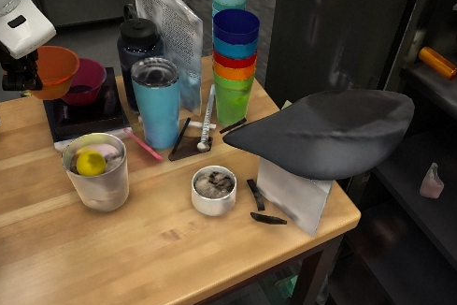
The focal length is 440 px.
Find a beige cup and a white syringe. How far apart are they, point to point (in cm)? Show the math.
Beige cup: pixel (102, 191), depth ~ 75.9 cm
White syringe: pixel (203, 145), depth ~ 92.5 cm
Difference across the image ~ 16.3 cm
Depth difference = 92.5 - 75.9 = 16.6 cm
Straight-line distance = sqrt(difference across the image**2 + depth difference**2) = sqrt(16.3**2 + 16.6**2) = 23.3 cm
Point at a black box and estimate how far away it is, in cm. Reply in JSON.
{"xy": [103, 115], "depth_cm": 91.7}
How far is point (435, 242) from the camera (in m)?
1.172
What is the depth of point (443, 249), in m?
1.153
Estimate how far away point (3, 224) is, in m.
0.776
